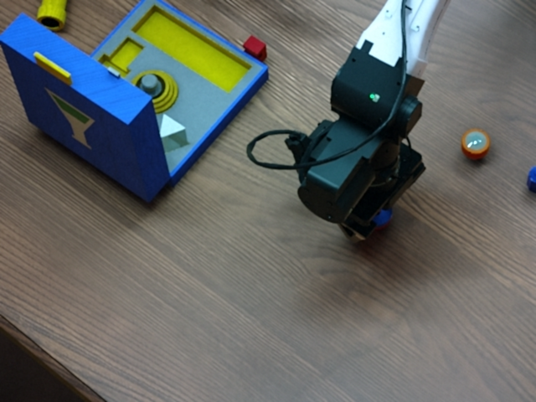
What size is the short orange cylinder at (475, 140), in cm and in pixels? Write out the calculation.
Actual span ≈ 3.5 cm
Opposite edges: (475, 128), (475, 158)
Apparent span = 158 - 128 = 30 px
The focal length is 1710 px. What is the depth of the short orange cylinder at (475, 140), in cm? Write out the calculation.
Distance from the camera = focal length * actual span / apparent span = 1710 * 3.5 / 30 = 199.5 cm
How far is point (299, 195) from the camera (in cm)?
172.0
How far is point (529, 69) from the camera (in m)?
1.997
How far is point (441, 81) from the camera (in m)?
1.996
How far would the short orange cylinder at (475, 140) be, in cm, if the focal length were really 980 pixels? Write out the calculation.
Distance from the camera = focal length * actual span / apparent span = 980 * 3.5 / 30 = 114.3 cm
